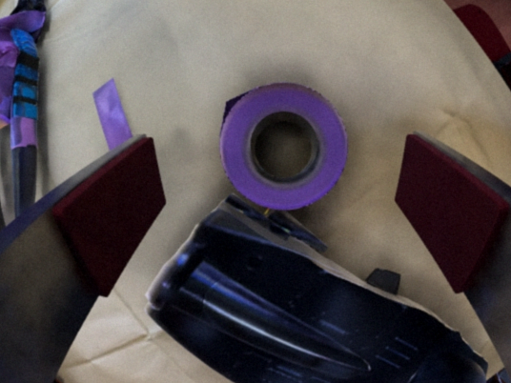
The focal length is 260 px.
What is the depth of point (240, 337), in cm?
8.2
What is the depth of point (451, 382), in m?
0.066
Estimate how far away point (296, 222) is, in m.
0.098
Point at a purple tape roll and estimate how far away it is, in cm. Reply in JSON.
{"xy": [259, 103], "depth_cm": 8.6}
